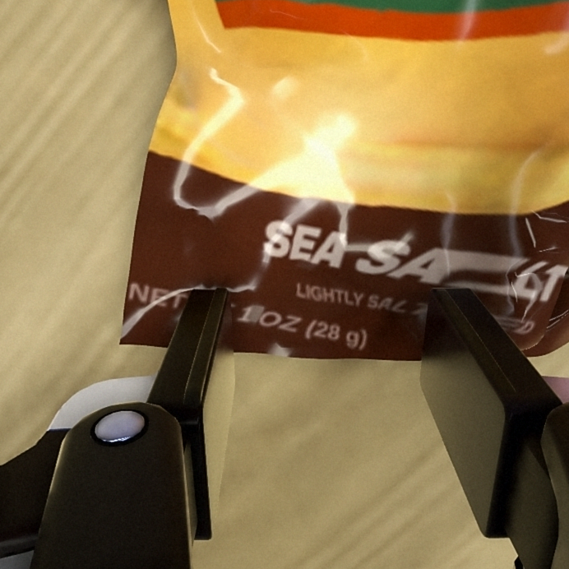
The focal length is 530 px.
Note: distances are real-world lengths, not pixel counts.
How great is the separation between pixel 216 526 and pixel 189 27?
0.129m

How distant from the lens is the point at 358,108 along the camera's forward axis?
9.8cm

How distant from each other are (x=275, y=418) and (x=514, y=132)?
92 mm

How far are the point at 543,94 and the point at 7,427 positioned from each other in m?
0.146

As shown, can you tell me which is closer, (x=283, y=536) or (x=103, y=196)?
(x=103, y=196)

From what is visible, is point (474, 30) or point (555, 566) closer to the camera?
point (555, 566)

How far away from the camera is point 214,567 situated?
0.155 metres

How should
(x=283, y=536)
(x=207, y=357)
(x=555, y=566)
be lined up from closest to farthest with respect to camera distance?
(x=555, y=566), (x=207, y=357), (x=283, y=536)

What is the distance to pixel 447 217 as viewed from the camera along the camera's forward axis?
98 millimetres

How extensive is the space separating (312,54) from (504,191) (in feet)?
0.136

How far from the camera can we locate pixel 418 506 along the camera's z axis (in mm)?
149

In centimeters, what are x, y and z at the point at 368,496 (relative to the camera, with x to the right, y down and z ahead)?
(2.4, 5.9, 14.8)

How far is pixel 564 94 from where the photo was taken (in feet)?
0.253

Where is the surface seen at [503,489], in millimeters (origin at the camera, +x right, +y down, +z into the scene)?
(27, 26, 66)

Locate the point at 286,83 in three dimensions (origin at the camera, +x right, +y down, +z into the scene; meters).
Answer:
(0.000, -0.038, 0.099)

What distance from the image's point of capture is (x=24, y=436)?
143mm

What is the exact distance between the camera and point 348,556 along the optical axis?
154 mm

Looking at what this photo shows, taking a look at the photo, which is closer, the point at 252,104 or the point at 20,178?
the point at 252,104

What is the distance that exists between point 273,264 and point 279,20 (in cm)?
4.5

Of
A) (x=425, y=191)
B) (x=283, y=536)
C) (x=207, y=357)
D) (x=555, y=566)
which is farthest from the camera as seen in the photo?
(x=283, y=536)

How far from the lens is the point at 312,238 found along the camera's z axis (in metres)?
0.108

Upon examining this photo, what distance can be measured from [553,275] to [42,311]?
0.117m

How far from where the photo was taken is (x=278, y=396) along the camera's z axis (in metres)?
0.140
